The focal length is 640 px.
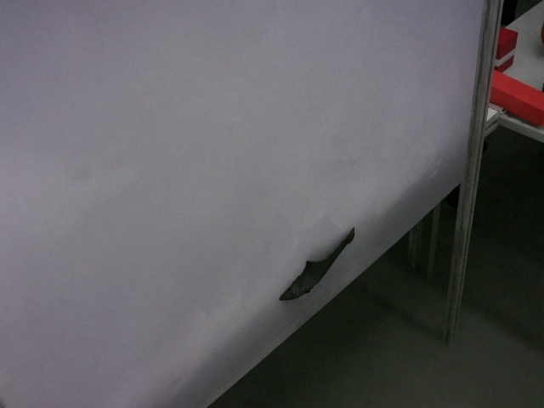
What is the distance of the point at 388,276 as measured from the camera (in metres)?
2.167

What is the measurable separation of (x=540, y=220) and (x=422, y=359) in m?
0.750

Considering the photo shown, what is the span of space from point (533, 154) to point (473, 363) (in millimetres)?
1044

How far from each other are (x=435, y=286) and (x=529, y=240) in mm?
393

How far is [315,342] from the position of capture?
199.9 cm

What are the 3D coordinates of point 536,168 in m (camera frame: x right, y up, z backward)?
(1.030, 0.137, -2.493)

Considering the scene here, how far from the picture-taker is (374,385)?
6.137 feet

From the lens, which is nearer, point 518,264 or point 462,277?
point 462,277

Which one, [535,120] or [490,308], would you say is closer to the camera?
[535,120]

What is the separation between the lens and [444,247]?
2238 millimetres

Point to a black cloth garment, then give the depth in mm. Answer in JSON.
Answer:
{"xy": [320, 267], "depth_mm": 1172}

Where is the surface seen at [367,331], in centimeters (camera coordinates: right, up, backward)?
(30.0, -40.1, -201.1)

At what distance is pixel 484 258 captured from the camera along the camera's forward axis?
218.4 cm

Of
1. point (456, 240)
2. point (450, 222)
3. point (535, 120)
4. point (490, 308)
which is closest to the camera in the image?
point (535, 120)

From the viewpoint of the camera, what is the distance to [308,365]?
76.49 inches

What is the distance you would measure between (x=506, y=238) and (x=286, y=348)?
87.9 centimetres

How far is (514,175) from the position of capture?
2.477 m

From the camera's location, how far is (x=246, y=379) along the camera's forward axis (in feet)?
6.323
